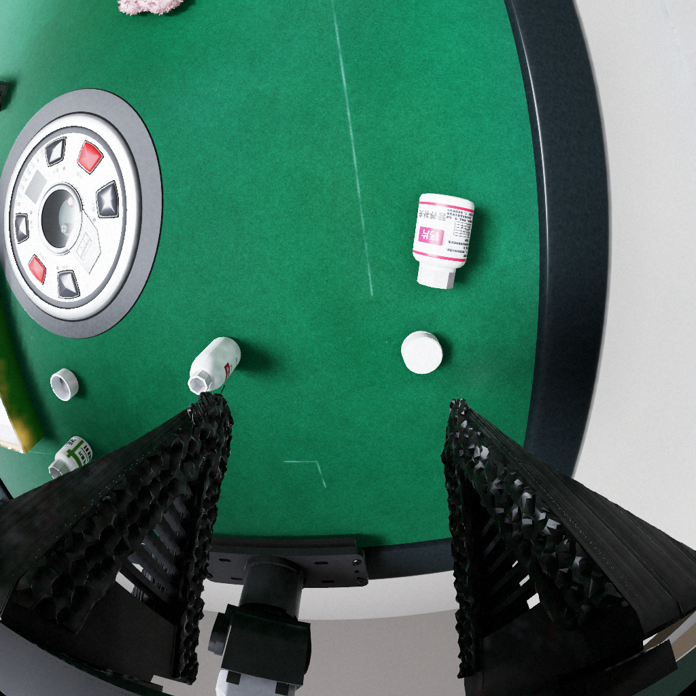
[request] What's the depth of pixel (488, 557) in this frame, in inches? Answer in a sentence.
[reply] The camera depth at pixel (488, 557) is 2.7 inches.
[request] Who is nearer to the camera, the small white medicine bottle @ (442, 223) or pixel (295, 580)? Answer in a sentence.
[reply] The nearer to the camera, of the small white medicine bottle @ (442, 223) and pixel (295, 580), is the small white medicine bottle @ (442, 223).
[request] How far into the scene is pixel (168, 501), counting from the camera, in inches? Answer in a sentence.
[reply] The estimated depth of pixel (168, 501) from the camera is 2.4 inches.
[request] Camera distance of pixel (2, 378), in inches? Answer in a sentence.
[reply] The depth of pixel (2, 378) is 10.2 inches.
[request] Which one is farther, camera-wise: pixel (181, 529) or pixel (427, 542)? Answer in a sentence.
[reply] Seen from the camera, of pixel (181, 529) and pixel (427, 542) the further one is pixel (427, 542).
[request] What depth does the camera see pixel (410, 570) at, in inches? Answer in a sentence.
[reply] Pixel (410, 570) appears at a camera distance of 14.3 inches.
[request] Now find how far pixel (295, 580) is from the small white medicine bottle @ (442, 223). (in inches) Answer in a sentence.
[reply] distance from the small white medicine bottle @ (442, 223) to pixel (295, 580) is roughly 13.8 inches
